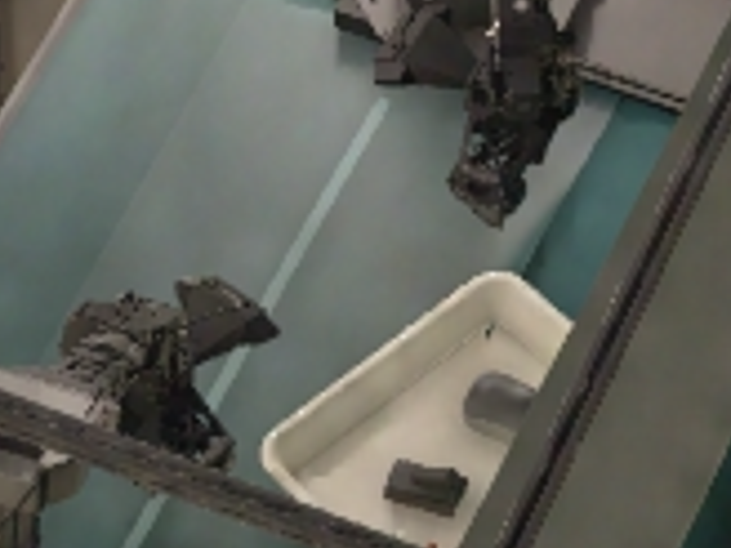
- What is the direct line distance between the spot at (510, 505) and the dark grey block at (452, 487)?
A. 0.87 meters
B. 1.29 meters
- A
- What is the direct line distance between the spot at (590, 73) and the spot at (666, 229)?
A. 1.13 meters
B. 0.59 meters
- A
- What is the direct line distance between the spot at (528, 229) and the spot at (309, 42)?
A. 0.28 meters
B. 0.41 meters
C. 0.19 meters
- A
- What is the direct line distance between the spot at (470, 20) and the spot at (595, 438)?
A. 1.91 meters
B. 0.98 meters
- B
